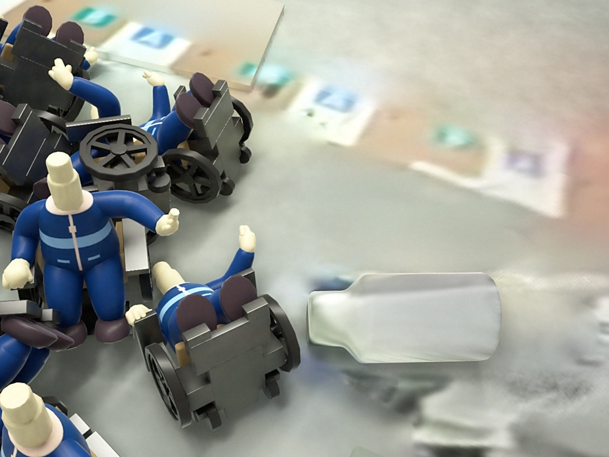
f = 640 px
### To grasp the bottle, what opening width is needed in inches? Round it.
1

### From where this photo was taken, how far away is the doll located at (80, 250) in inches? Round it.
8

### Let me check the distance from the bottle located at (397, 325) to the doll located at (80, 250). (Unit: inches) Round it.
4

